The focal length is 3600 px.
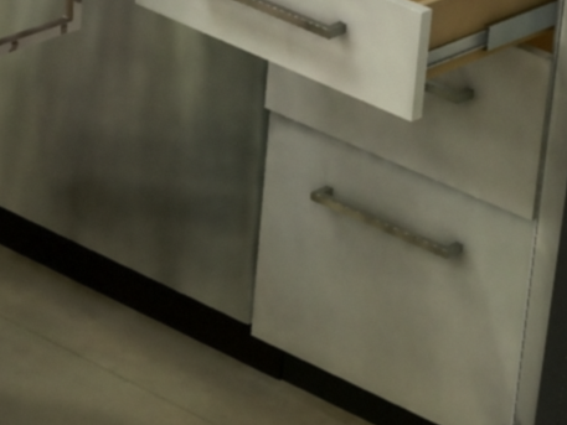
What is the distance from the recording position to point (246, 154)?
4.876 m

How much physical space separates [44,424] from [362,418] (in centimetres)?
44.4

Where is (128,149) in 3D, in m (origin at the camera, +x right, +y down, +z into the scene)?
(-0.217, -0.088, 5.034)

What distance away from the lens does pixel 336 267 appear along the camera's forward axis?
4.825 meters

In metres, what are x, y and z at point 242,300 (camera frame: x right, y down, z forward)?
(-0.057, 0.122, 4.971)

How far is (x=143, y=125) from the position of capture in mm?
4999

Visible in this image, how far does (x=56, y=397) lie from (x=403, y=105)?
3.015ft

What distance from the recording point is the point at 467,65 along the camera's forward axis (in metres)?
4.556

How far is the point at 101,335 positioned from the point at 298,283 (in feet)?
1.311

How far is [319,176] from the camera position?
4.800 meters

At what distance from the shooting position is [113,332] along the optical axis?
5164mm

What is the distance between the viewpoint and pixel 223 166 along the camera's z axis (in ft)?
16.121

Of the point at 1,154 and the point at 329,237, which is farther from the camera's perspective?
the point at 1,154

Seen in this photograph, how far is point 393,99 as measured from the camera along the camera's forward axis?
428.6 centimetres

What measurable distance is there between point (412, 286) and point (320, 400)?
0.350 meters

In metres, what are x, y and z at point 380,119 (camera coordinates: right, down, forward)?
(0.126, -0.121, 4.682)

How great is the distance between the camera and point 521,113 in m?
4.517

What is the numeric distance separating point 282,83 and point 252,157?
13.7 centimetres

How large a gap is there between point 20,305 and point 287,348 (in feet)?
1.588
